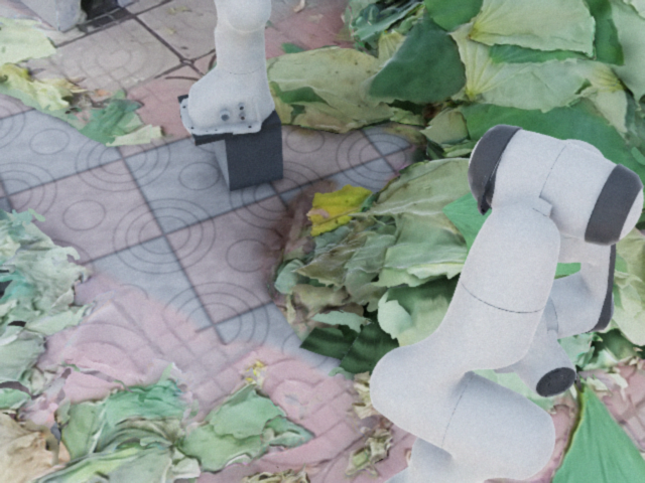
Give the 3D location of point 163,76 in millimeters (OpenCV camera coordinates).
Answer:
(-450, -467, 2531)

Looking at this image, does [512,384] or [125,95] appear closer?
[512,384]

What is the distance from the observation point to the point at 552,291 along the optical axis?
4.699 ft

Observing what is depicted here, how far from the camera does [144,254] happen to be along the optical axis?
2.09 meters

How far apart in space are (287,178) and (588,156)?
124.7cm

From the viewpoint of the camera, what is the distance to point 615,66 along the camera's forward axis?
2290mm

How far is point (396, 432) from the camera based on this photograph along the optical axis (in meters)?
1.77

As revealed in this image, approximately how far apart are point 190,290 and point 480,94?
2.830 feet

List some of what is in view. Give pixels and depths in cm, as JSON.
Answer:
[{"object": "scattered wilted leaves", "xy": [44, 342], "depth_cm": 189.2}, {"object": "dark leaf", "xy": [435, 69], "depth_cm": 230.1}, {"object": "big pale leaf", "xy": [435, 255], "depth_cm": 185.5}, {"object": "leaf scraps", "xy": [103, 130], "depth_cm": 237.4}]

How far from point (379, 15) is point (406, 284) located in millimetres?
1085

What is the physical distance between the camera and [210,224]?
2149 mm

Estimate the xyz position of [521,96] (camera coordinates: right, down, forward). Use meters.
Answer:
(0.491, -0.360, 2.205)

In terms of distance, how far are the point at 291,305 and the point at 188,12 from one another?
1.19 meters

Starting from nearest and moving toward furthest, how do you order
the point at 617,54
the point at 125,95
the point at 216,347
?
the point at 216,347 → the point at 617,54 → the point at 125,95

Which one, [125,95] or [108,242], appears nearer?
[108,242]

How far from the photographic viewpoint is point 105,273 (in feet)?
6.71

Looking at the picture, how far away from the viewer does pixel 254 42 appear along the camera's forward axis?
1.94 meters

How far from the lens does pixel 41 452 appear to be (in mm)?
1717
